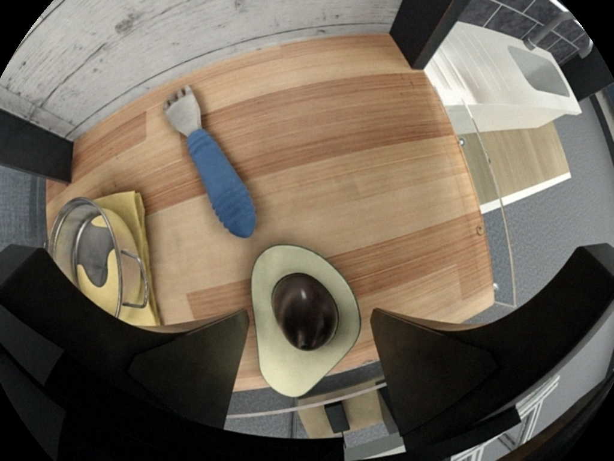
the blue-handled utensil at (208, 159) further than 30 cm from cam
True or false? false
how much farther is the spot at pixel (247, 147) compared to the spot at pixel (354, 323)
[cm] A rough figure will do. Answer in a sentence. The spot at pixel (247, 147) is more remote from the camera than the spot at pixel (354, 323) by 3 cm.
what depth is the silver pot at (86, 251) at
[cm] A rough figure will do. Answer in a sentence. The image puts the silver pot at (86, 251) at a depth of 13 cm.
